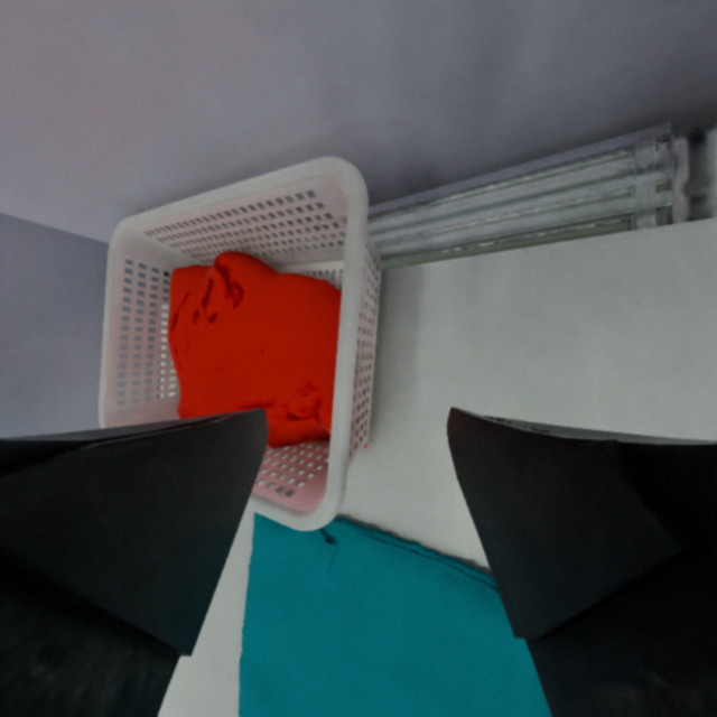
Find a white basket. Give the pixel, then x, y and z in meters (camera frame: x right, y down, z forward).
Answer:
(348,195), at (-0.006, -0.105, 0.190)

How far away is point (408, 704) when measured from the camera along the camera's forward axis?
0.270m

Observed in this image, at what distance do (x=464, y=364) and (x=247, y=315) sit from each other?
8.80 inches

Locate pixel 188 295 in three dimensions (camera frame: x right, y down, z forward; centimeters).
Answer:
(-20.0, -7.5, 34.8)

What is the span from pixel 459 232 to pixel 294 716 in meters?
0.559

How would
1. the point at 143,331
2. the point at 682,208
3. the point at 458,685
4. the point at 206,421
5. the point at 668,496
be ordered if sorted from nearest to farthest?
the point at 668,496
the point at 206,421
the point at 682,208
the point at 458,685
the point at 143,331

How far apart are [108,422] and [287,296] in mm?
272

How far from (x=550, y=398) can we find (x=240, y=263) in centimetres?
32.4

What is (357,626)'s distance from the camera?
0.299 metres

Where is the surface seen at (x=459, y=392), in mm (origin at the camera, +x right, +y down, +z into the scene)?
(89, 30, 259)

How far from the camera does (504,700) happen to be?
0.227m

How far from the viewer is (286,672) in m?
0.341

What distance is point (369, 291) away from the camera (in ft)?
0.822

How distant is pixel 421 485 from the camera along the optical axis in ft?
0.901

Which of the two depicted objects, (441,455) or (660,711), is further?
(441,455)

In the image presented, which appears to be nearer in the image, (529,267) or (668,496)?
(668,496)

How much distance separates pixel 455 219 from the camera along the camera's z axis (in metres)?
0.275

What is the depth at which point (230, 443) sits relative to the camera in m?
0.076
